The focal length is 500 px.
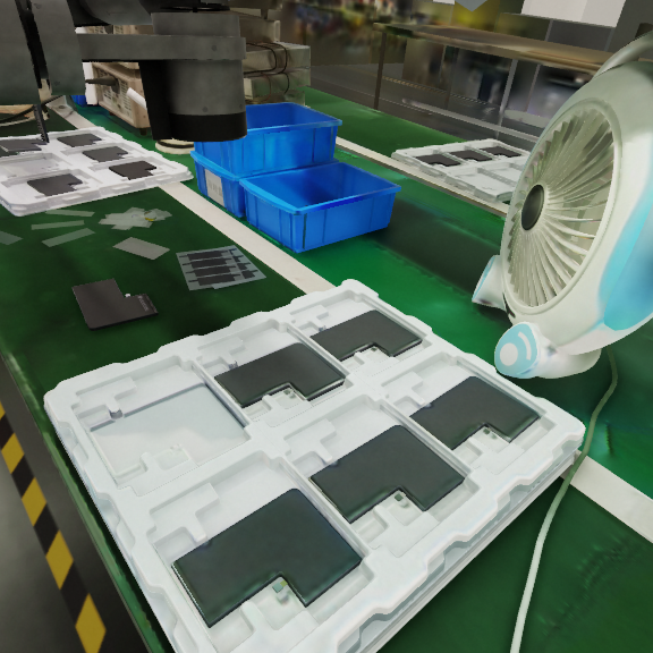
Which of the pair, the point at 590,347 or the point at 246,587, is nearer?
the point at 246,587

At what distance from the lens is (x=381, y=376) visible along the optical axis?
419 millimetres

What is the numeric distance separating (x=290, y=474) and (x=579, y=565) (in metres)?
0.205

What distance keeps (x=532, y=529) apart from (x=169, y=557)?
24.6cm

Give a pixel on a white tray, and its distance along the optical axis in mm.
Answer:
(172, 441), 359 mm

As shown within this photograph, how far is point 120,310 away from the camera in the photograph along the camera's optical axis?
20.61 inches

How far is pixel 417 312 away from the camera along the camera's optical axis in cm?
57.7

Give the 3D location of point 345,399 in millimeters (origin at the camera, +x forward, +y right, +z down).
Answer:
(393, 15, 58)

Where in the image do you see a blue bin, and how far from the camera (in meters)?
(287, 146), 0.744 meters

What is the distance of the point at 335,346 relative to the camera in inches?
18.07

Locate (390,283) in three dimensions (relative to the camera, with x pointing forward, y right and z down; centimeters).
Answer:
(62.7, 8.1, -5.3)

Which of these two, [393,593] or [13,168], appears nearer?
[393,593]

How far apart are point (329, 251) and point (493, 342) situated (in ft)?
0.865

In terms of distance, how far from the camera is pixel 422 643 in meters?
0.280

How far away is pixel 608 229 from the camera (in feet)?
1.201

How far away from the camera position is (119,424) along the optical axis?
0.368 meters

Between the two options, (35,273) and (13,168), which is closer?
(35,273)

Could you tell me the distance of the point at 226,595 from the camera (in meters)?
0.267

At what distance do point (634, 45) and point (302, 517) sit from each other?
1.498 feet
